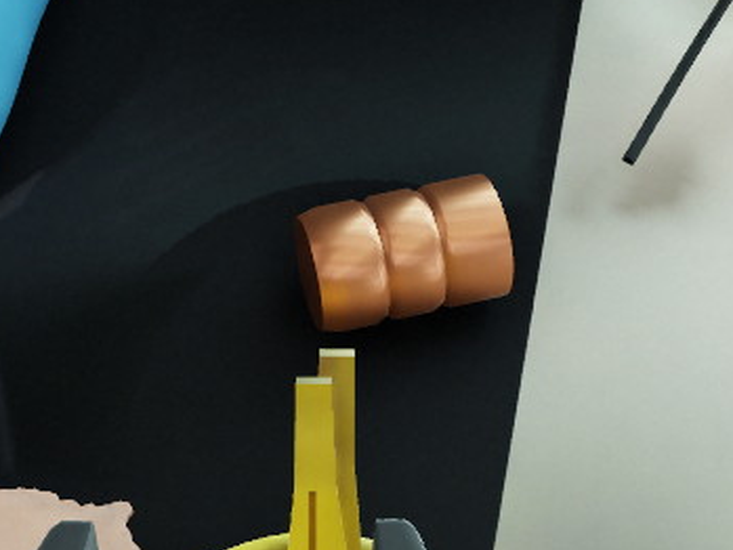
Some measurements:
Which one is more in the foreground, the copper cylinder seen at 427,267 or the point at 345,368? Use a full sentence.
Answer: Of the copper cylinder seen at 427,267 and the point at 345,368, the camera is closer to the point at 345,368.
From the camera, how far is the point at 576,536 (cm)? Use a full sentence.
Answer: The point at 576,536 appears at a camera distance of 22.8cm.
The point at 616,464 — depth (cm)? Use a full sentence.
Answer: The range from the camera to the point at 616,464 is 23.6cm.
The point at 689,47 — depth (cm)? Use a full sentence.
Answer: The point at 689,47 is at a depth of 28.7cm.
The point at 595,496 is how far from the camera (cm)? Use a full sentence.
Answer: From the lens, the point at 595,496 is about 23.2cm away.
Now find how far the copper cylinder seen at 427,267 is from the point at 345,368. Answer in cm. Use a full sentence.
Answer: As the crow flies, the point at 345,368 to the copper cylinder seen at 427,267 is 9.4cm.
